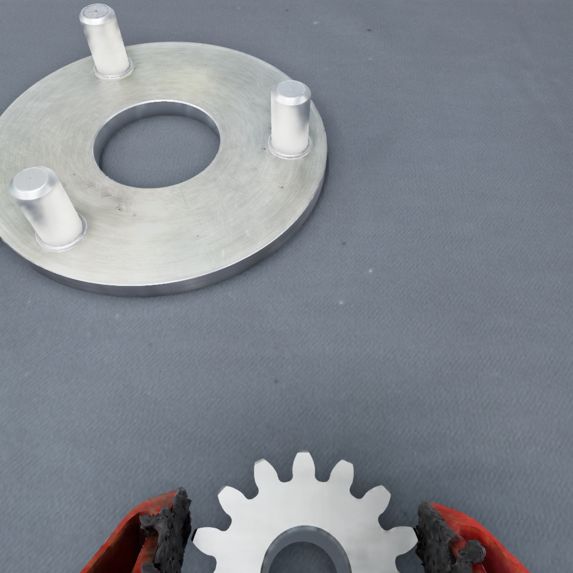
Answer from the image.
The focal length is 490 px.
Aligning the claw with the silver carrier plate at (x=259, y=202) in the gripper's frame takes 1 inch left and 3 inches up.
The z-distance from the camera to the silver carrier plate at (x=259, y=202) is 7 inches.
